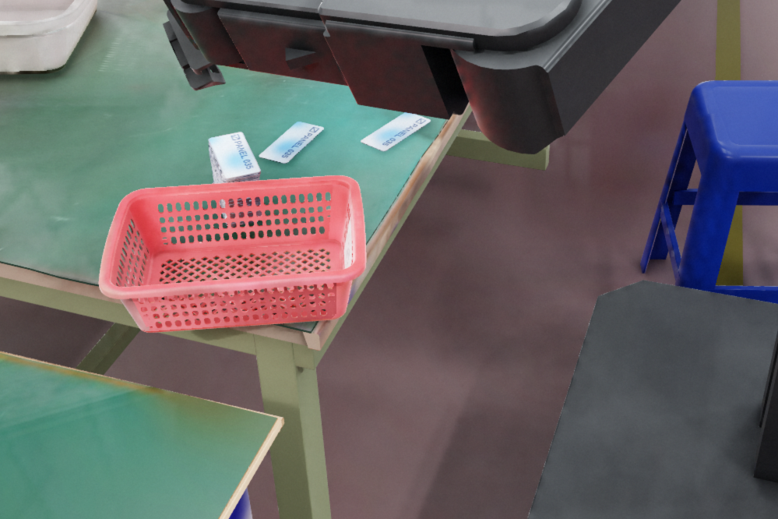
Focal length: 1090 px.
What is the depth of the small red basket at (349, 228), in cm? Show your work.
Physical size ≈ 22.8 cm
Edge pixels: (101, 263), (365, 245)
Size in pixels = sqrt((365 - 101)^2 + (263 - 245)^2) = 265 px
Distance from the camera = focal length * physical size / size in pixels = 1090 * 22.8 / 265 = 93.8 cm
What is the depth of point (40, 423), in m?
0.877
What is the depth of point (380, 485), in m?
1.758
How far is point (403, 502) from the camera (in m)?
1.727
